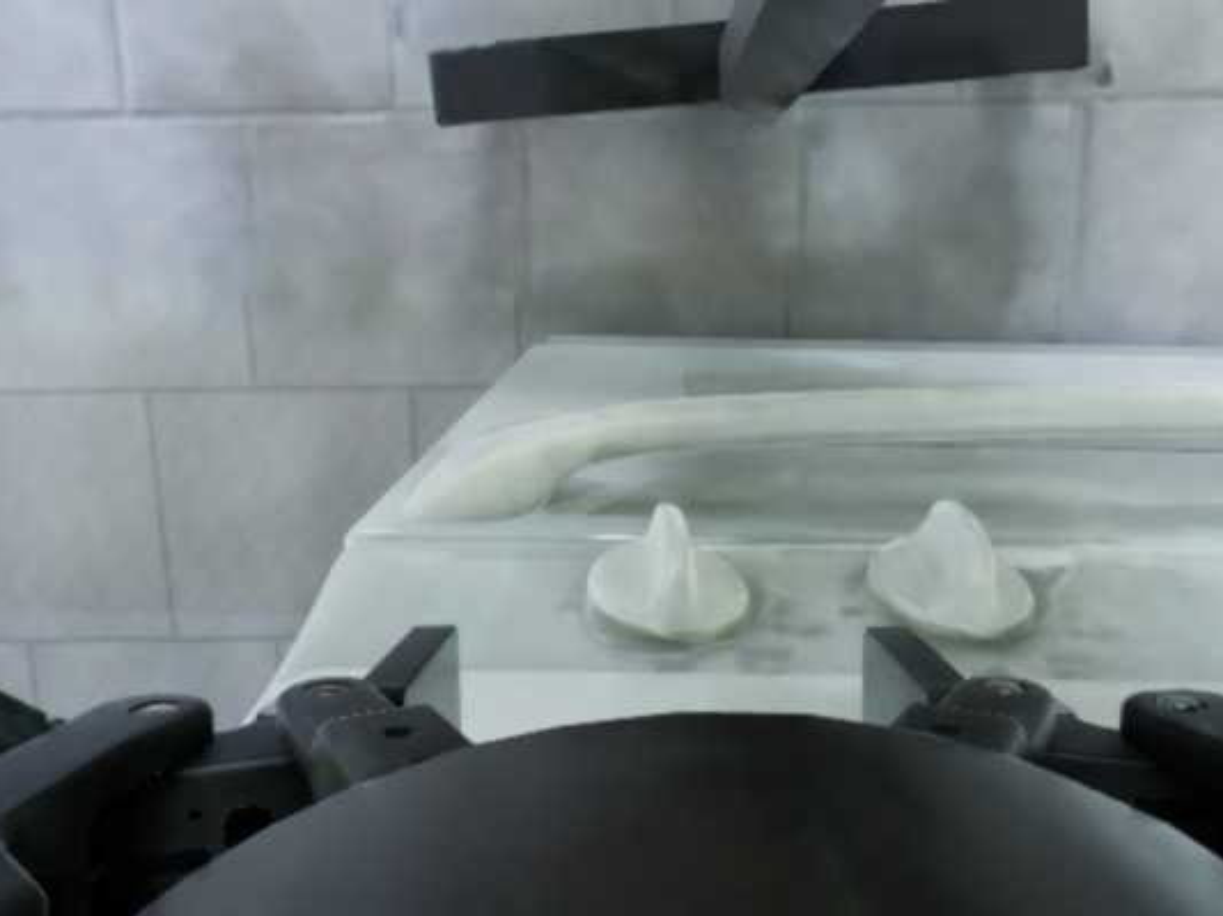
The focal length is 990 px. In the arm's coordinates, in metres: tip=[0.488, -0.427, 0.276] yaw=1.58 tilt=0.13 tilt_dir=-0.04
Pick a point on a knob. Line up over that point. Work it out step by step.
Knob: at (641, 593)
Going straight down, the gripper lands at: (653, 445)
Offset right in the picture: about -0.003 m
Offset up in the picture: about -0.027 m
Picture right, in the arm's axes = (cos(yaw), sin(yaw)) = (cos(1.58), sin(1.58)) = (-0.009, 1.000)
Picture up, in the arm's axes = (-sin(yaw), cos(yaw)) = (-1.000, -0.009)
Move = offset right * picture right + offset up * picture up = -0.003 * (-0.009, 1.000) + (-0.027) * (-1.000, -0.009) = (0.027, -0.003) m
Target = tip + move = (0.488, -0.427) + (0.027, -0.003) = (0.515, -0.430) m
Length of the move = sqrt(0.027^2 + (-0.003)^2) = 0.027 m
Lined up already (within 0.02 m)? 0.027 >= 0.02, so no
